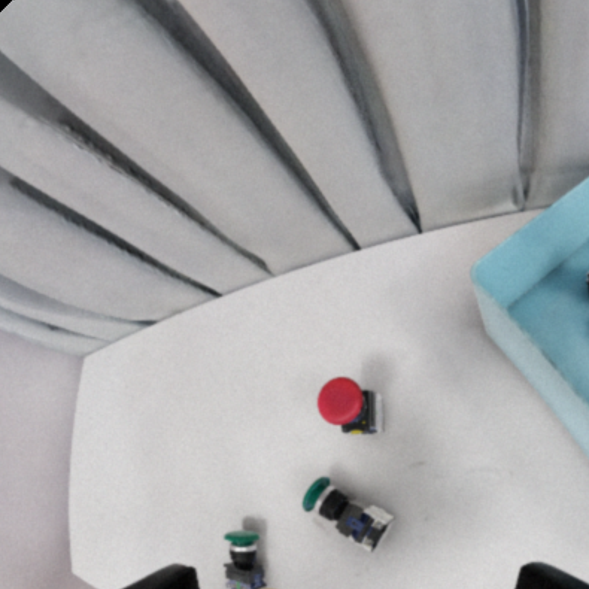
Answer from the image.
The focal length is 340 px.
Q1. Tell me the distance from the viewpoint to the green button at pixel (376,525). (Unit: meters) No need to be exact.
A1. around 0.23 m

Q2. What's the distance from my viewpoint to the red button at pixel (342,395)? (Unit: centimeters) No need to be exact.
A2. around 25 cm

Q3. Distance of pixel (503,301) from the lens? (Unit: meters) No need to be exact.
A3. around 0.27 m

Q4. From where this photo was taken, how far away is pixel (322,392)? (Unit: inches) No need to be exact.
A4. around 10 in

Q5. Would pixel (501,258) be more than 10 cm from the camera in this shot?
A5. yep

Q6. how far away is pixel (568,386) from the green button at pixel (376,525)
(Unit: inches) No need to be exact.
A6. around 7 in

